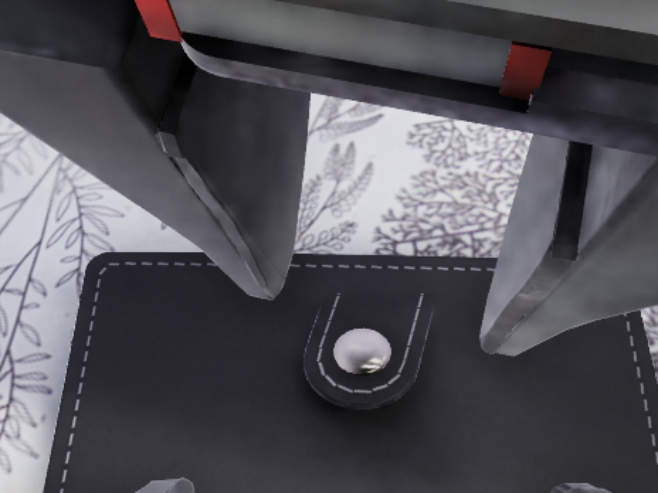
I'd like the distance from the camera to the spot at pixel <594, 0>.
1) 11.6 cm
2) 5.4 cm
2)
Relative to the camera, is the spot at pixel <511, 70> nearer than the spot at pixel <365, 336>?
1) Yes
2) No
1)
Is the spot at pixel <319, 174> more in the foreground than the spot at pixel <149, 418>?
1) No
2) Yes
1)
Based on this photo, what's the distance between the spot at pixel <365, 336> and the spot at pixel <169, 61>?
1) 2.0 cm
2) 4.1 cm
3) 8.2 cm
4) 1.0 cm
3)
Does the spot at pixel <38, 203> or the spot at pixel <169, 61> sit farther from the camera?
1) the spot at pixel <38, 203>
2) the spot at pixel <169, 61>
1)
